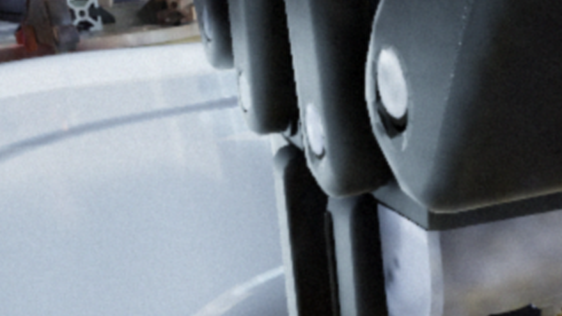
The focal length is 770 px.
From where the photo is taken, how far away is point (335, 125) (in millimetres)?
63

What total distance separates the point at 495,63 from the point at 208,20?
75 mm

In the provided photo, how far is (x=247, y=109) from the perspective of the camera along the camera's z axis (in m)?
0.097

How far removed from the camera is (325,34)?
0.061m

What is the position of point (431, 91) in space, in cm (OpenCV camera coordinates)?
(0.9, -0.4, 4.3)

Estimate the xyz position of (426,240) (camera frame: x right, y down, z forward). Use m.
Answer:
(0.012, 0.007, 0.062)

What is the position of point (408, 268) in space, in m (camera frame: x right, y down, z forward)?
(0.011, 0.010, 0.066)

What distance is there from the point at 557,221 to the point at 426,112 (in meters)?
0.025

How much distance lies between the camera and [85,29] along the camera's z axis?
0.564 m

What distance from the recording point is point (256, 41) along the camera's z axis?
90 mm

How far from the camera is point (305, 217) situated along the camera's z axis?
0.095 meters

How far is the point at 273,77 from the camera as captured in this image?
0.301 ft

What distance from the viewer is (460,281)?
0.062 meters

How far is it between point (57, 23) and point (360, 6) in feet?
1.336

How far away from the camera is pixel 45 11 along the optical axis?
1.458ft
